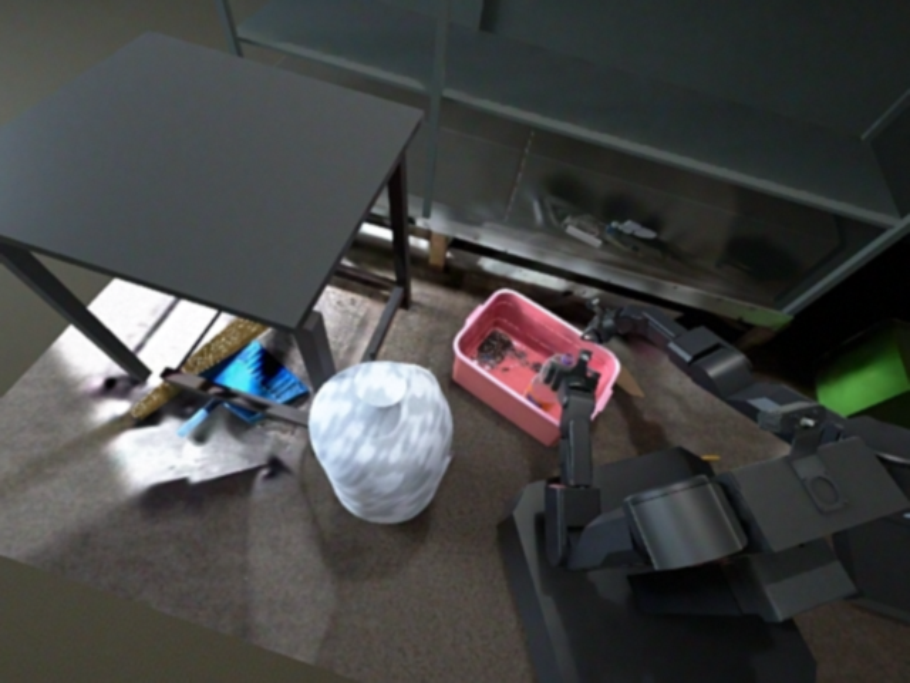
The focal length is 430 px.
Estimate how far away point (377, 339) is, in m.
1.438
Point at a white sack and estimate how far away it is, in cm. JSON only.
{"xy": [354, 440], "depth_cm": 82.3}
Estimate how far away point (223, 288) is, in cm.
74.4
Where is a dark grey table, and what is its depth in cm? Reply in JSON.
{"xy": [202, 195], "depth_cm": 84.7}
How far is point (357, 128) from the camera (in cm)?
101.4
